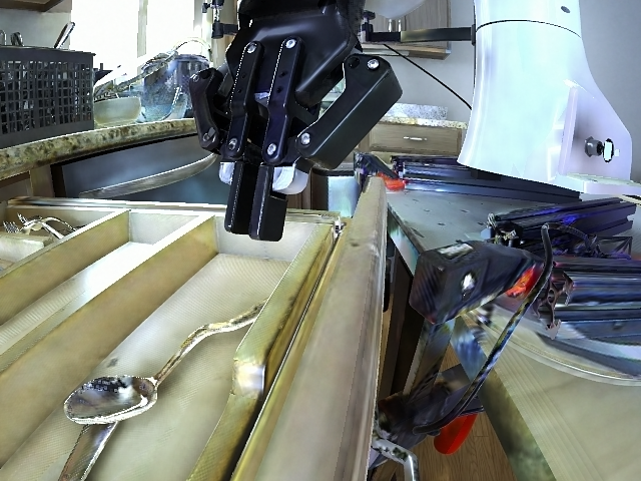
[request] So which is further, the silver small spoon at (x=119, y=401) or the point at (x=318, y=357)?
[reply] silver small spoon at (x=119, y=401)
[request] How far is the point at (x=629, y=162) from where the picture was taken (centimeters)? Number only.
[reply] 23
[request] What's the z-distance of the point at (x=185, y=371) from the camera (centimeters)? Number only.
[reply] 14
